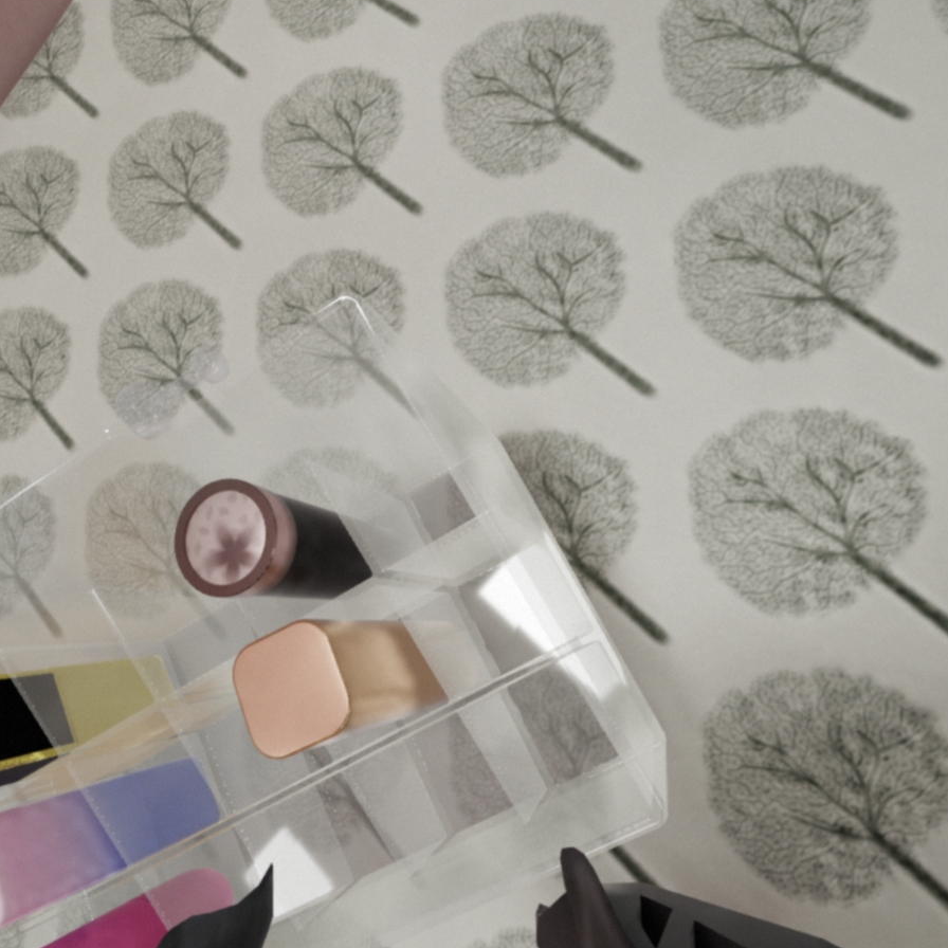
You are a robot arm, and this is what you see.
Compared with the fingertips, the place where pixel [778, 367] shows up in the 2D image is higher.
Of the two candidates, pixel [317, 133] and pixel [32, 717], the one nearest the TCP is pixel [32, 717].
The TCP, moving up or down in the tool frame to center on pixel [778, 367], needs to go 9.2 cm up.
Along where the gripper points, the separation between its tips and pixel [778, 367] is 7.1 cm.
